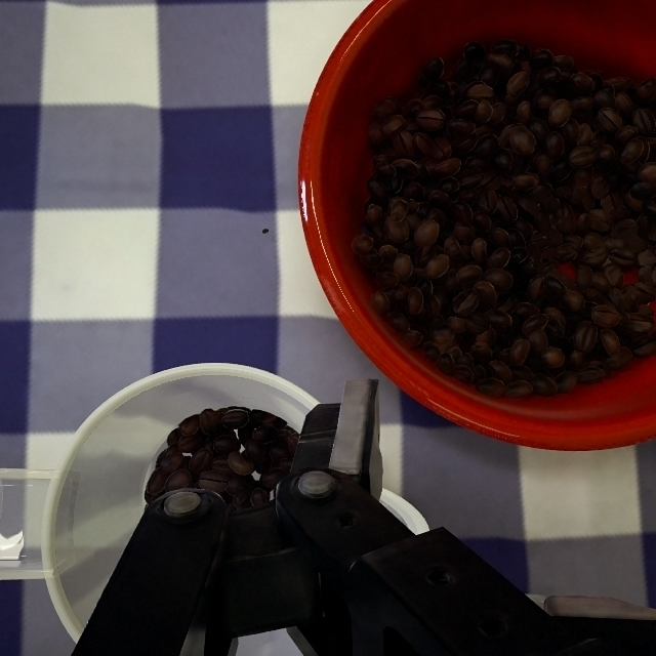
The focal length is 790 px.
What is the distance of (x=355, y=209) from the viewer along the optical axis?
0.27 meters

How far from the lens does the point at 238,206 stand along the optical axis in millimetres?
292

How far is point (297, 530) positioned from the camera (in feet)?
0.35

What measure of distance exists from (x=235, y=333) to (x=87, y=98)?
104 millimetres

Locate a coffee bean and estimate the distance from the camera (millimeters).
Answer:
(581, 342), 263 millimeters

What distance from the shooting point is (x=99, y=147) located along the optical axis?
0.29m

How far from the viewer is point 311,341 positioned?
28.8 cm

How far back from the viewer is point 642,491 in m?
0.29

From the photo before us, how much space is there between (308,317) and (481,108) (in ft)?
0.31

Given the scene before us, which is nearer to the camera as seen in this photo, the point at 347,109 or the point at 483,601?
the point at 483,601

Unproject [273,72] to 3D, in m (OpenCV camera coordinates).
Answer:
(-0.021, -0.097, 0.299)

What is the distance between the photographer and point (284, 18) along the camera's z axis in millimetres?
302

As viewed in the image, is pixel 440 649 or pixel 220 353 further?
pixel 220 353

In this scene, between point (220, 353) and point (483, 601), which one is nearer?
point (483, 601)

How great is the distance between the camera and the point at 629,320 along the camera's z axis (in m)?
0.27

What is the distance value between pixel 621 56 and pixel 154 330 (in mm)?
193

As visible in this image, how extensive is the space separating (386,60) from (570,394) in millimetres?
127

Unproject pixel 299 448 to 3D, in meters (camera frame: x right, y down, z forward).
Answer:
(-0.005, 0.021, 0.137)
